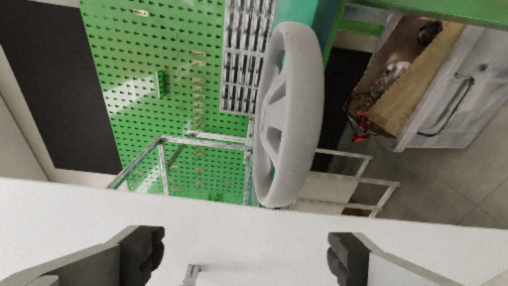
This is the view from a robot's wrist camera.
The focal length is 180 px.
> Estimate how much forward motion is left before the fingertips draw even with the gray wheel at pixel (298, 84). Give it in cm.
About 9.2 cm.
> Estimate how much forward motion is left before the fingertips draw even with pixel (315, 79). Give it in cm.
About 9.5 cm.
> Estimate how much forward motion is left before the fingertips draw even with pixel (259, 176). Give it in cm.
About 29.8 cm.
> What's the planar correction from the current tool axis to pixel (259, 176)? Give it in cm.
Right 2.1 cm / down 3.4 cm.
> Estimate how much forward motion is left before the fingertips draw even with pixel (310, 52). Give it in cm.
About 10.4 cm.
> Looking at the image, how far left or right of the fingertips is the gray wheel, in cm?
Right 4.9 cm.
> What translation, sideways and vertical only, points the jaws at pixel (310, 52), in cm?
Right 6.4 cm / up 13.9 cm.
